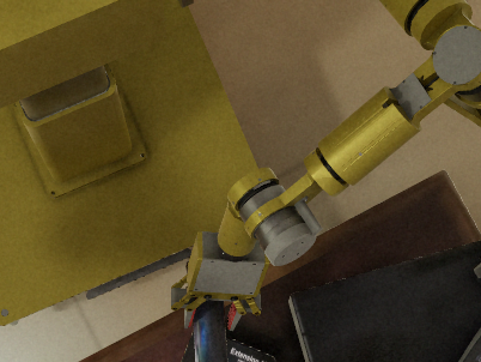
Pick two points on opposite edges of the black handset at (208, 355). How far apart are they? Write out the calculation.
True size: about 4.3 cm
Endpoints: (195, 356), (227, 354)
Size in pixels = sqrt((227 - 195)^2 + (356 - 354)^2) = 32 px
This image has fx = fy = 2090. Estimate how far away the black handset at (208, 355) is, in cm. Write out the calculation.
Depth = focal length * true size / size in pixels = 2090 * 4.3 / 32 = 280.8 cm
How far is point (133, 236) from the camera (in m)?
3.462
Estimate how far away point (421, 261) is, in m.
2.892
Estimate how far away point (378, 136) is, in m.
2.399
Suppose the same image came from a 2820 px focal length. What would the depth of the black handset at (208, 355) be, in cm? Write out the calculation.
Depth = focal length * true size / size in pixels = 2820 * 4.3 / 32 = 378.9 cm
